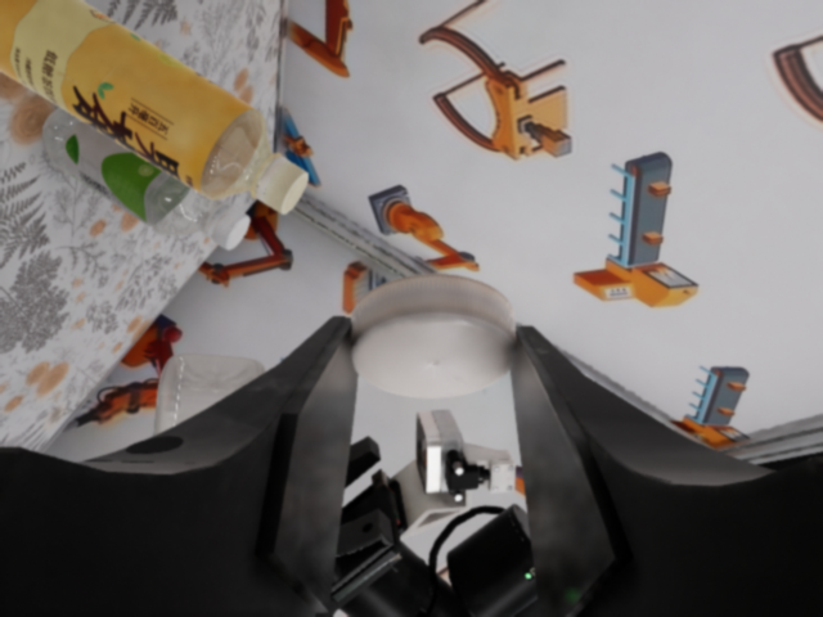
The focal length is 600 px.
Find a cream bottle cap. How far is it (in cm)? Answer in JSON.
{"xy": [287, 192], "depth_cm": 35.7}
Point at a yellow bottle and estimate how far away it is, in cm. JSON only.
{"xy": [115, 99], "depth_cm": 34.2}
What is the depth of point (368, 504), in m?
0.38
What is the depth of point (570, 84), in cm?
64.8
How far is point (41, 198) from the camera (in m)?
0.51
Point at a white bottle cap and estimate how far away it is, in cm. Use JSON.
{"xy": [230, 228], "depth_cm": 46.8}
